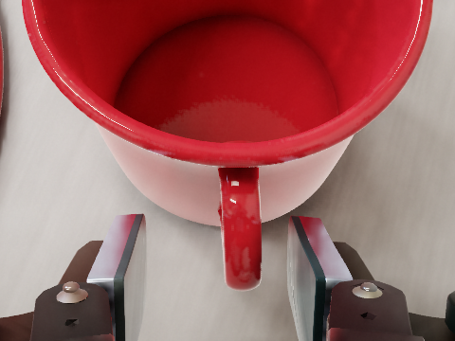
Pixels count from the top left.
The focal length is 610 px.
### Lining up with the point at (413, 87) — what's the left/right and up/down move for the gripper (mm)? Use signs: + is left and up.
-70, 28

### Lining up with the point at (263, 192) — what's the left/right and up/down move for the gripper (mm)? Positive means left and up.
-12, 10

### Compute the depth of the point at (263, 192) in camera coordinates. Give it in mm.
159

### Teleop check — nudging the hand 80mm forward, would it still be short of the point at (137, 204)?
No.

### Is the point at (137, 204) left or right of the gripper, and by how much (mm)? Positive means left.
25

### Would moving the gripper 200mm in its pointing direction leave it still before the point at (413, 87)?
No.

